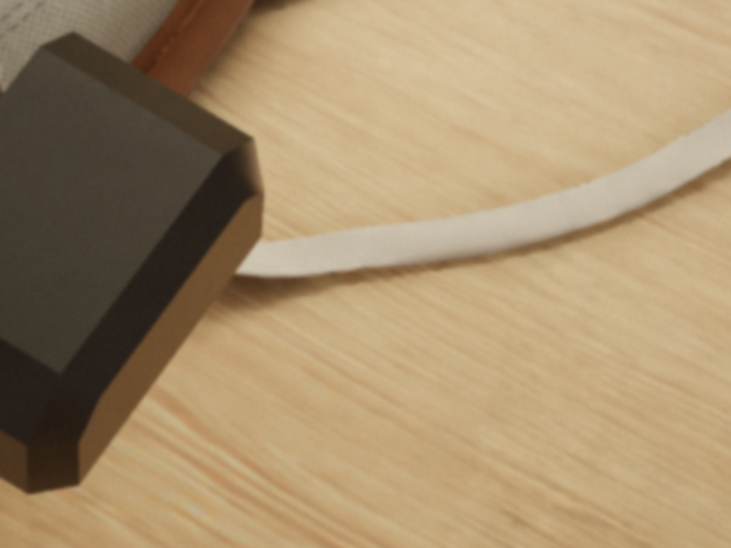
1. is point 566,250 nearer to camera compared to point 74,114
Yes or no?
no
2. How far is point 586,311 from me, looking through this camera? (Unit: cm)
Point 586,311 sits about 89.1 centimetres away.
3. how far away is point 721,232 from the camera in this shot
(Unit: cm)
Looks like 89.9 centimetres.
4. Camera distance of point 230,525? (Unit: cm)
Depth: 86.8 centimetres.
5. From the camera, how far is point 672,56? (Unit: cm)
Its depth is about 91.5 centimetres.
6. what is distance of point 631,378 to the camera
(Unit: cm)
The camera is 88.5 centimetres from point 631,378.
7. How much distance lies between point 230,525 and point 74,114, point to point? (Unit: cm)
Just about 13.2 centimetres.
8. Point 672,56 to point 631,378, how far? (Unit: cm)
Somewhere around 6.5 centimetres.
